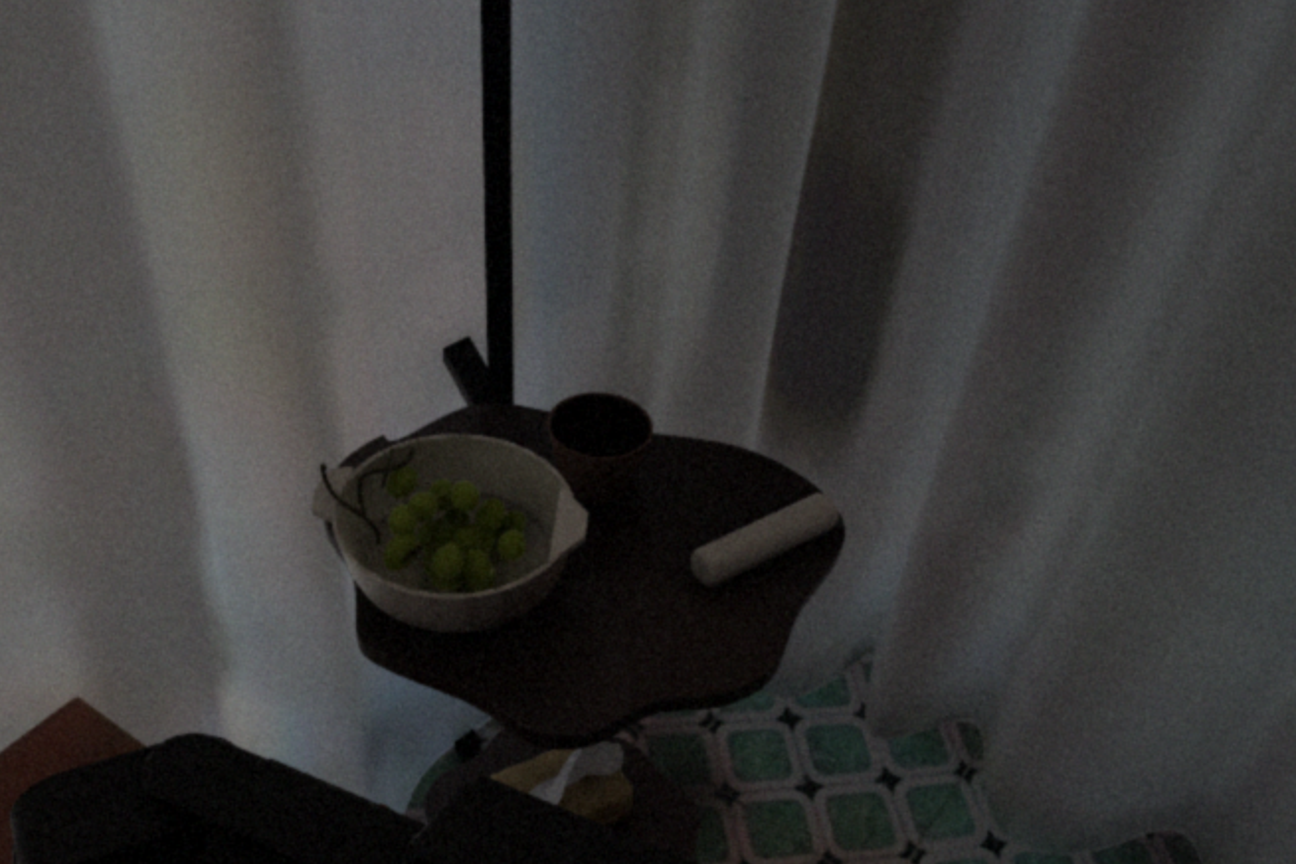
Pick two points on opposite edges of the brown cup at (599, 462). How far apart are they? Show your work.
Physical size ≈ 9.1 cm
Edges: (599, 393), (599, 503)
Apparent size = 503 − 393 = 110 px
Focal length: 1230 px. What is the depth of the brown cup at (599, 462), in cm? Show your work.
Distance from the camera = focal length × physical size ÷ apparent size = 1230 × 9.1 ÷ 110 = 101.8 cm
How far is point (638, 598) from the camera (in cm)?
91.8
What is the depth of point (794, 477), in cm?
103.9
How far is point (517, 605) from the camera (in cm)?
85.7
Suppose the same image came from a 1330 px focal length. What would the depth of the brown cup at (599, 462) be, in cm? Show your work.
Distance from the camera = focal length × physical size ÷ apparent size = 1330 × 9.1 ÷ 110 = 110.0 cm
